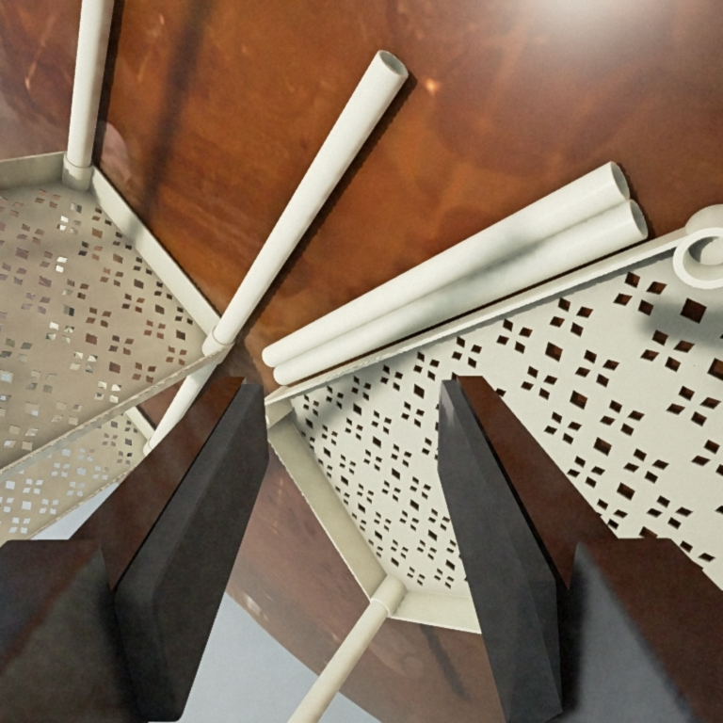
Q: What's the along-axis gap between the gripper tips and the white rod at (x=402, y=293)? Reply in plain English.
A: Along where the gripper points, the separation between its tips and the white rod at (x=402, y=293) is 17.2 centimetres.
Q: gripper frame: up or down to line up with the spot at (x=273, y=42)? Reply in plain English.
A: In the gripper's frame, the vertical direction toward the spot at (x=273, y=42) is up.
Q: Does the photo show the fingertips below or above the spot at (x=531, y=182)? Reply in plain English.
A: The fingertips appear below the spot at (x=531, y=182) in the photo.
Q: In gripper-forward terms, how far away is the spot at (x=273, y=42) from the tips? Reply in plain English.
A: Measured along the approach axis, the fingertips are short of the spot at (x=273, y=42) by 20.9 centimetres.
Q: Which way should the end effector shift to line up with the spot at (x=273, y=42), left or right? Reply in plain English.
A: The spot at (x=273, y=42) lies to the gripper's left.
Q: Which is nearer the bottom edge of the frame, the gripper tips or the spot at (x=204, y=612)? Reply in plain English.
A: The spot at (x=204, y=612) is nearer the bottom of the frame than the gripper tips.
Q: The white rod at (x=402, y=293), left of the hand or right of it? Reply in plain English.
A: To reach the white rod at (x=402, y=293), the hand has to go right.
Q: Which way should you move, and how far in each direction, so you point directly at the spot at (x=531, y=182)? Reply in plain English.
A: The end effector points straight at the spot at (x=531, y=182) after shifting 7.3 centimetres right and 3.9 centimetres up.
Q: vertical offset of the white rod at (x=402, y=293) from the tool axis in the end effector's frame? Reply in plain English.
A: The TCP, moving up or down in the gripper frame to center on the white rod at (x=402, y=293), needs to go 1.4 centimetres down.
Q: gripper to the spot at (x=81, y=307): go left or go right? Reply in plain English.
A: For alignment with the spot at (x=81, y=307), the direction of travel is left.
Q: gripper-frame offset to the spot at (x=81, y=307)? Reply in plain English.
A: Measured from the fingertips in the end effector's frame, the spot at (x=81, y=307) lies 20.0 centimetres left, 4.3 centimetres down and 26.6 centimetres forward.
